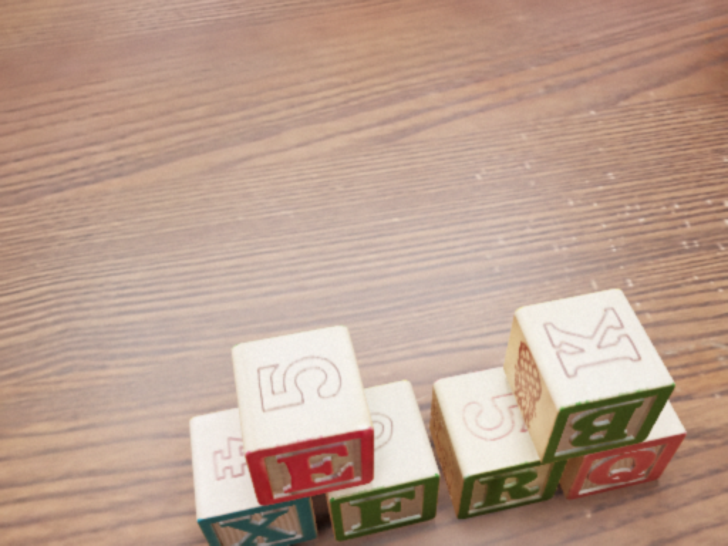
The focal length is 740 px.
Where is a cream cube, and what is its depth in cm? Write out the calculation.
Position in the image: (310, 390)
Endpoints: (289, 334), (318, 494)
Span in the image = √((318 - 289)² + (494 - 334)²) = 163 px
Real span ≈ 4.1 cm
Depth = focal length × real span / span in the image = 740 × 4.1 / 163 = 18.6 cm
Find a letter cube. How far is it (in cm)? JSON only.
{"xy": [492, 451], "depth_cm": 19.7}
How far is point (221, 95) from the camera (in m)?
0.352
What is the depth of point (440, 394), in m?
0.209
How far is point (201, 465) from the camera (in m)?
0.196
